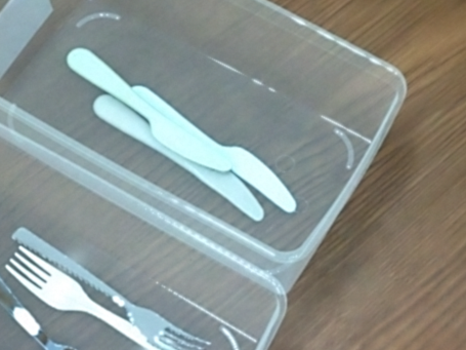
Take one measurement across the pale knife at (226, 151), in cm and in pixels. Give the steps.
Real size: about 16.4 cm
Edge pixels: (138, 86), (294, 202)
Size in pixels = sqrt((294 - 138)^2 + (202 - 86)^2) = 194 px
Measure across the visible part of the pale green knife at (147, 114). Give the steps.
Real size: about 16.4 cm
Edge pixels: (69, 53), (219, 170)
Size in pixels = sqrt((219 - 69)^2 + (170 - 53)^2) = 190 px
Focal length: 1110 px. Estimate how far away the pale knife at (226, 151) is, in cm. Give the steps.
Depth = focal length * real size / size in pixels = 1110 * 16.4 / 194 = 93.8 cm
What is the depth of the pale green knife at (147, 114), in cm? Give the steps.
Depth = focal length * real size / size in pixels = 1110 * 16.4 / 190 = 95.8 cm
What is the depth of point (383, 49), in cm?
95.9
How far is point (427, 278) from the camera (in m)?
0.857
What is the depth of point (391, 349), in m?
0.830
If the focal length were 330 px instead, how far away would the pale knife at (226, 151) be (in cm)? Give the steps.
Depth = focal length * real size / size in pixels = 330 * 16.4 / 194 = 27.9 cm
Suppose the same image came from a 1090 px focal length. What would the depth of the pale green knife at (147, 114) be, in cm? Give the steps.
Depth = focal length * real size / size in pixels = 1090 * 16.4 / 190 = 94.1 cm
